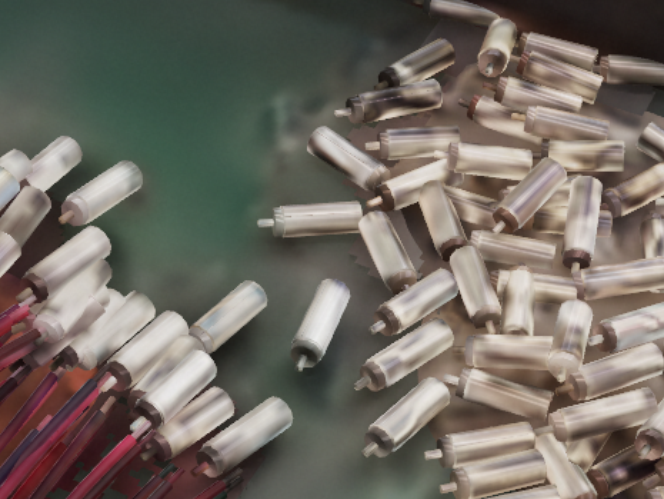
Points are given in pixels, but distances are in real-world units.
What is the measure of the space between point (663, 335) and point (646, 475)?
0.02 meters

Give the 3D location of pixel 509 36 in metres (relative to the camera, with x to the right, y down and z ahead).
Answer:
(0.030, -0.036, 0.383)

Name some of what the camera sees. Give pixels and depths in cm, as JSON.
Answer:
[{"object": "small silvery cylinder", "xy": [421, 298], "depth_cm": 34.2}]

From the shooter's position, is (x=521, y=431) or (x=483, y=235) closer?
(x=521, y=431)

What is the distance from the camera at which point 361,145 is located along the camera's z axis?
37.3 centimetres

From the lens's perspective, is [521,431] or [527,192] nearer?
[521,431]

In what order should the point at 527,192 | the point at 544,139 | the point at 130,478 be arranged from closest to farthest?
the point at 130,478, the point at 527,192, the point at 544,139

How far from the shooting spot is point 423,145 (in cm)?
36.8

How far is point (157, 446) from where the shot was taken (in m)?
0.32

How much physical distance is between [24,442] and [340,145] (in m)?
0.09

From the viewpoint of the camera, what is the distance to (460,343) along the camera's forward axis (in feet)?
1.12

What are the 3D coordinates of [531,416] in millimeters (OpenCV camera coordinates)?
(29, 25, 330)

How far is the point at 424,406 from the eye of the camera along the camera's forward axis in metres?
0.33

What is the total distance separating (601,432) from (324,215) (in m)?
0.06

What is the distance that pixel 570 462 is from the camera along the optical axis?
32.1 cm

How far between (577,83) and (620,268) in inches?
1.87

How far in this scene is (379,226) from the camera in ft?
1.16

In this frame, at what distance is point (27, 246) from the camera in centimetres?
34.9
